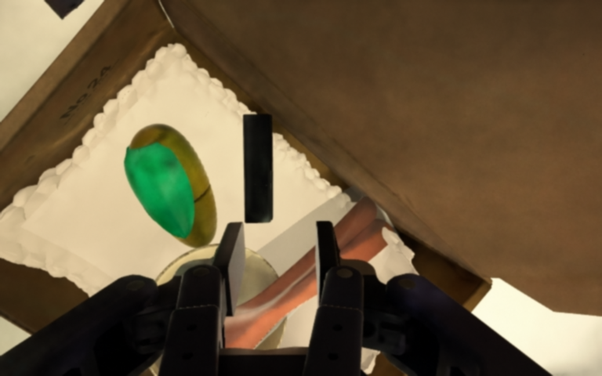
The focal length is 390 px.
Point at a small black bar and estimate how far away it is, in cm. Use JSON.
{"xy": [259, 168], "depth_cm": 24.1}
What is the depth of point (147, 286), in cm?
11.6
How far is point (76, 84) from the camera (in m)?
0.176
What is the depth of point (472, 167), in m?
0.152
